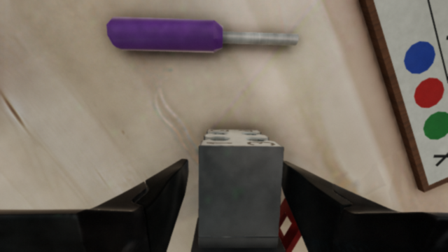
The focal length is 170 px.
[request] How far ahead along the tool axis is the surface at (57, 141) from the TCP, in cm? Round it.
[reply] Around 3 cm forward.
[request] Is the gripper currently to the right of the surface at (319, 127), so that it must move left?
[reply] No.
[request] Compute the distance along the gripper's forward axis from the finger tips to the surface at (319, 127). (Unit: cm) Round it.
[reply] Approximately 3 cm.
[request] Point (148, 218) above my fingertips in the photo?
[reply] No.
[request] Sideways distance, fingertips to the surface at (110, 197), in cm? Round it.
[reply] That's 10 cm left.
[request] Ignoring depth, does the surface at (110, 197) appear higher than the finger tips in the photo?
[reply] No.
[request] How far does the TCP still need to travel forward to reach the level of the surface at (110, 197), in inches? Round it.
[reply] Approximately 1 in.
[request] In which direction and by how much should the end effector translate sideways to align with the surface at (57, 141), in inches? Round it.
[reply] Around 5 in left.
